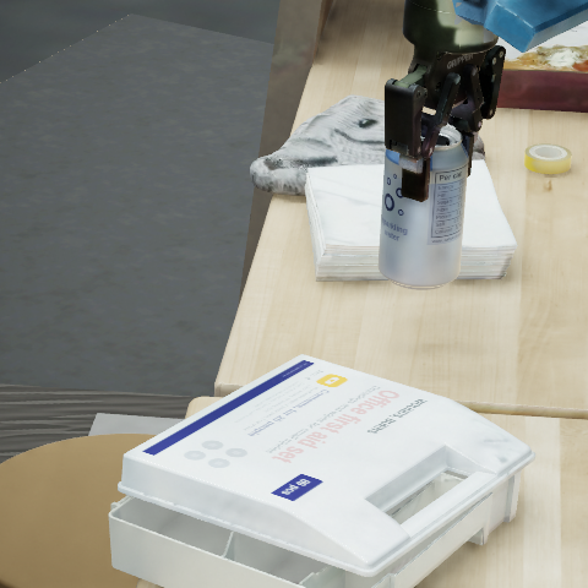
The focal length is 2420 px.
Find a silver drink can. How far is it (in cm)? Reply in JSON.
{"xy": [424, 260], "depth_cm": 190.7}
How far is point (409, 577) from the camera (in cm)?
161.5
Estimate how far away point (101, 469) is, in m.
2.428
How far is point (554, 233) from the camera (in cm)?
219.6
